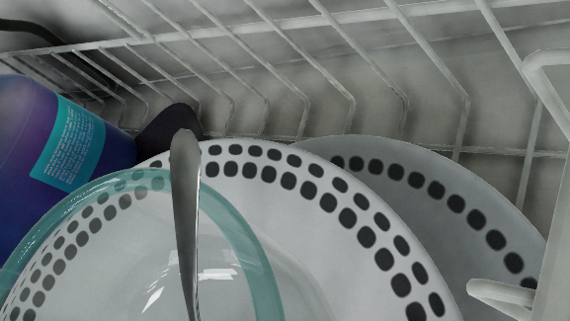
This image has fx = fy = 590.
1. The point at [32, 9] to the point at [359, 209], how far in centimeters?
32.8 cm
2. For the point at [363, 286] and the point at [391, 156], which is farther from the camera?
the point at [391, 156]
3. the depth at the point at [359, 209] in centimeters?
23.4 cm
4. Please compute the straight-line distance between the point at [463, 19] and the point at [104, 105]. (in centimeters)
34.4 cm
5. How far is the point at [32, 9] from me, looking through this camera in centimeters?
43.2 cm
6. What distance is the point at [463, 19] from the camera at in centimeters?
33.1 cm
